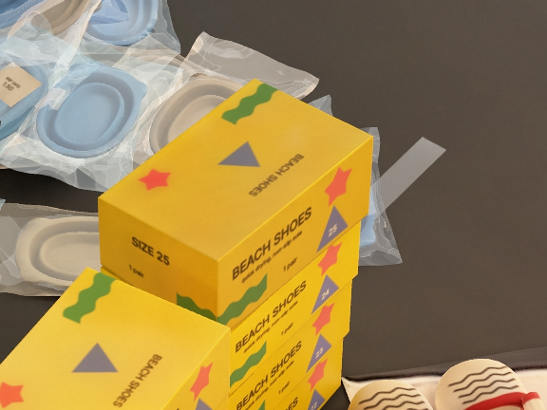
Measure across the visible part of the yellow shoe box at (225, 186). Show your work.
Real span ≈ 16.1 cm
Edges: (180, 133), (298, 273)
Apparent span = √((298 − 180)² + (273 − 133)²) = 183 px
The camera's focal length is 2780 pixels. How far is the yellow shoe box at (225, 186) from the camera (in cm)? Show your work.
Distance from the camera = focal length × real span ÷ apparent span = 2780 × 16.1 ÷ 183 = 244.6 cm
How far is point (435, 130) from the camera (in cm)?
292.7
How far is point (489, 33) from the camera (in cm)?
302.9
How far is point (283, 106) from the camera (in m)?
2.47
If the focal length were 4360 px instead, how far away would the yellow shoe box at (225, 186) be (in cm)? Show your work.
Distance from the camera = focal length × real span ÷ apparent span = 4360 × 16.1 ÷ 183 = 383.6 cm
